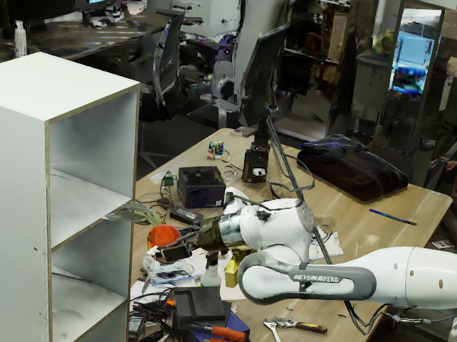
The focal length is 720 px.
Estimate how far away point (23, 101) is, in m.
1.447
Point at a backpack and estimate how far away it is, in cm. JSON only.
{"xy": [355, 178], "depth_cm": 324.9}
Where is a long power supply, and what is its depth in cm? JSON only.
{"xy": [188, 216], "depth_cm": 289.1}
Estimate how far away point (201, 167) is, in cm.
312.6
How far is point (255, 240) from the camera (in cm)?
141.5
